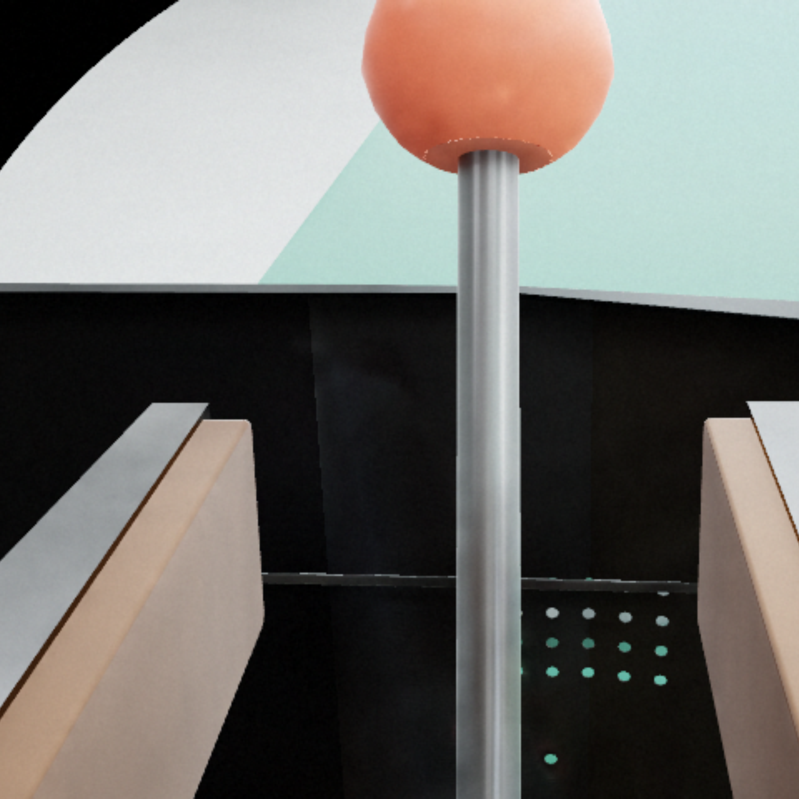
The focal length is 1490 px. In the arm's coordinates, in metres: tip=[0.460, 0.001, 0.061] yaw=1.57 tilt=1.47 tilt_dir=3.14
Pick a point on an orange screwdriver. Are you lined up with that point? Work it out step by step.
Orange screwdriver: pixel (518, 60)
Where the gripper would land if lowered straight down: (482, 653)
Error right in the image ≈ 0.003 m
Error up in the image ≈ 0.017 m
Image right, in the arm's axes = (cos(yaw), sin(yaw)) = (cos(1.57), sin(1.57)) = (0.001, 1.000)
Image up, in the arm's axes = (-sin(yaw), cos(yaw)) = (-1.000, 0.001)
Move = error right · image right + error up · image up = 0.003 · (0.001, 1.000) + 0.017 · (-1.000, 0.001) = (-0.017, 0.003) m
Goal = tip + move = (0.460, 0.001) + (-0.017, 0.003) = (0.443, 0.004) m
Distance to move = √((-0.017)² + 0.003²) = 0.017 m
Lined up (within 0.02 m)? 0.017 < 0.02, so yes
